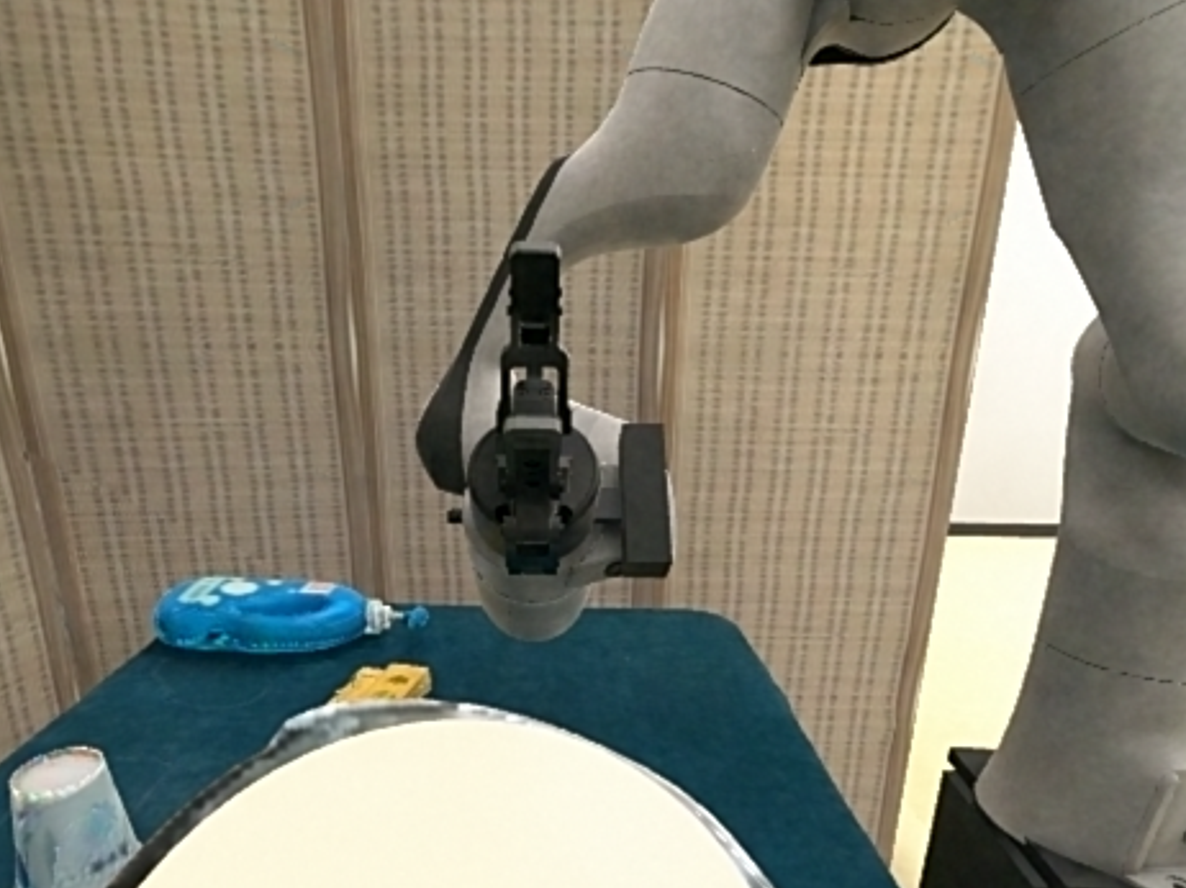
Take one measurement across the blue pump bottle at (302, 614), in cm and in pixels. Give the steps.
Actual size ≈ 29.2 cm
Opposite edges: (154, 614), (428, 614)
Size in pixels = 428 - 154 = 274 px
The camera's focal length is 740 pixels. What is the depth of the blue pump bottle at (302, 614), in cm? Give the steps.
Depth = focal length · actual size / size in pixels = 740 · 29.2 / 274 = 78.9 cm
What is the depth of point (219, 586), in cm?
84.5
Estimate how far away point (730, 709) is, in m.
0.72
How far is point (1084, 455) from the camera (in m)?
0.51
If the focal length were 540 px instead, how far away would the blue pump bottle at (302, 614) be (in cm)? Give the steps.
Depth = focal length · actual size / size in pixels = 540 · 29.2 / 274 = 57.5 cm
